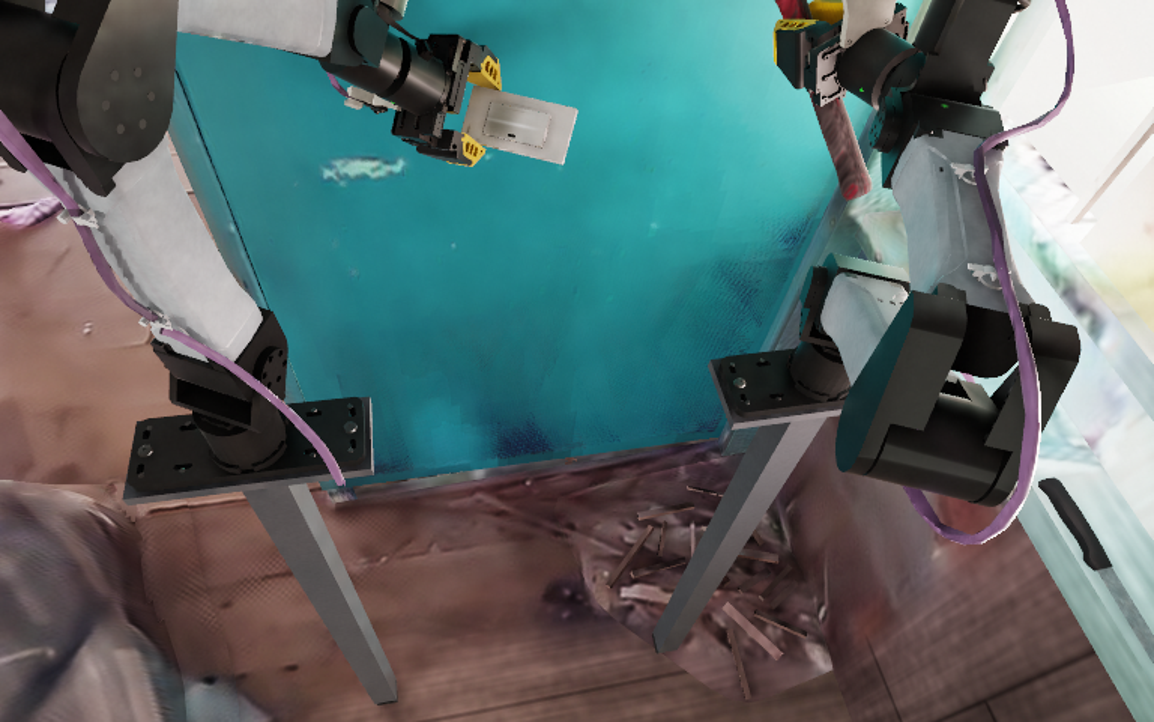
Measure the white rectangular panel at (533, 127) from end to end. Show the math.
Physical size ≈ 11.7 cm
Edge pixels: (466, 111), (570, 137)
Apparent size = √((570 − 466)² + (137 − 111)²) = 107 px
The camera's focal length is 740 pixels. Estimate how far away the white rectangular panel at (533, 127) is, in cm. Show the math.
Distance from the camera = focal length × physical size / apparent size = 740 × 11.7 / 107 = 80.9 cm
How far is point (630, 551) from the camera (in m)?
1.620
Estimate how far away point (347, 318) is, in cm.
118.7
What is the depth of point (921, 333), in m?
0.408
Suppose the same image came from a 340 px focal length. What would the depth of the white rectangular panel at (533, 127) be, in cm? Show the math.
Distance from the camera = focal length × physical size / apparent size = 340 × 11.7 / 107 = 37.2 cm
